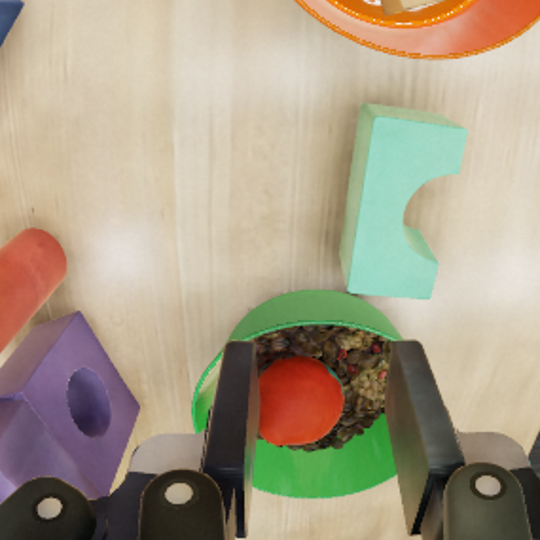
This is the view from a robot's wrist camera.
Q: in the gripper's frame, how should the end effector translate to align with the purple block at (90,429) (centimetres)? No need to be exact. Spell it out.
Twelve centimetres left; twelve centimetres down.

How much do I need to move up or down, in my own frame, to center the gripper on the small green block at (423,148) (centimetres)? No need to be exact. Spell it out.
Three centimetres up.

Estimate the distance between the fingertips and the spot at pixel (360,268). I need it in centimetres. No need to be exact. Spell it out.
Nine centimetres.

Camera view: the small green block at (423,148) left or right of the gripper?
Right.

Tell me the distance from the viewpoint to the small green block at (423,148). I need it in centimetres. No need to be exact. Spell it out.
Eighteen centimetres.

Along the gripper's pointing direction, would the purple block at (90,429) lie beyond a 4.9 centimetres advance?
Yes.

